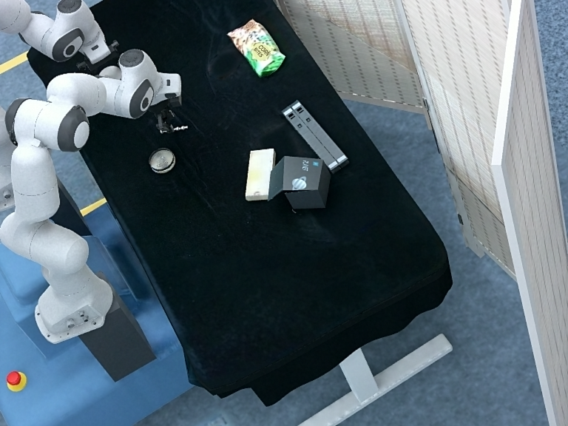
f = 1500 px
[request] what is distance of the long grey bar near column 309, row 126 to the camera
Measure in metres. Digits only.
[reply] 4.23
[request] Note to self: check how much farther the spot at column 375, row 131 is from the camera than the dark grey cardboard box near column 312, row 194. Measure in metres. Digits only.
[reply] 1.00
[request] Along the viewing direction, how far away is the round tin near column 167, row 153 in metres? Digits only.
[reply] 4.33
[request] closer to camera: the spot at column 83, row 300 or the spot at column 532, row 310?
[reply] spot at column 532, row 310
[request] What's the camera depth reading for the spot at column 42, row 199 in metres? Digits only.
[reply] 3.71
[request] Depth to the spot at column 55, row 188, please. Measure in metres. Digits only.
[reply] 3.73
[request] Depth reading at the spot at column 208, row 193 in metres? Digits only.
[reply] 4.22
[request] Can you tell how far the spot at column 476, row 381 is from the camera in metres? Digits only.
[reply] 4.50
